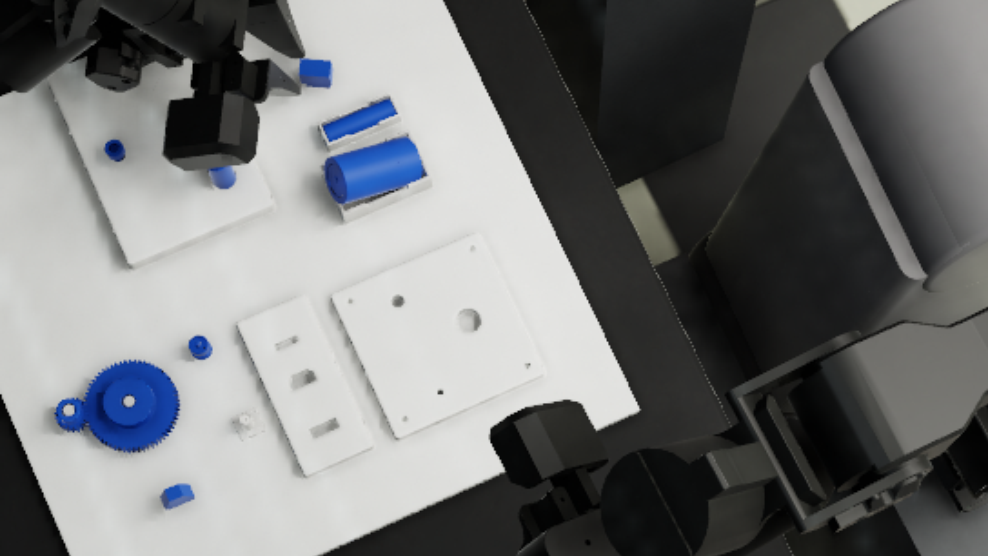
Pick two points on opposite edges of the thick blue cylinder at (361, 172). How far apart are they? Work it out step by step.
Physical size: about 6.4 cm
Edges: (327, 183), (419, 156)
Size in pixels = sqrt((419 - 327)^2 + (183 - 156)^2) = 96 px
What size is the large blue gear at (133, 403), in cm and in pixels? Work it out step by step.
Physical size: about 6.2 cm
Edges: (98, 439), (165, 372)
Size in pixels = sqrt((165 - 98)^2 + (439 - 372)^2) = 95 px
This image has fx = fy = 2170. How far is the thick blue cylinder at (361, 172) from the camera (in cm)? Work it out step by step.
Depth = focal length * physical size / size in pixels = 2170 * 6.4 / 96 = 144.7 cm
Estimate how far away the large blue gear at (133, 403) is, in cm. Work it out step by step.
Depth = focal length * physical size / size in pixels = 2170 * 6.2 / 95 = 141.6 cm
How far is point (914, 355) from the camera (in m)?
1.031
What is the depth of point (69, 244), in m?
1.475
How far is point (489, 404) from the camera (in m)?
1.473
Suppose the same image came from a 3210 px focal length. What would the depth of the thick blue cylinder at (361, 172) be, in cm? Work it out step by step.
Depth = focal length * physical size / size in pixels = 3210 * 6.4 / 96 = 214.0 cm
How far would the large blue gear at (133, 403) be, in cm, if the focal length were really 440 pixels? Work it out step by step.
Depth = focal length * physical size / size in pixels = 440 * 6.2 / 95 = 28.7 cm
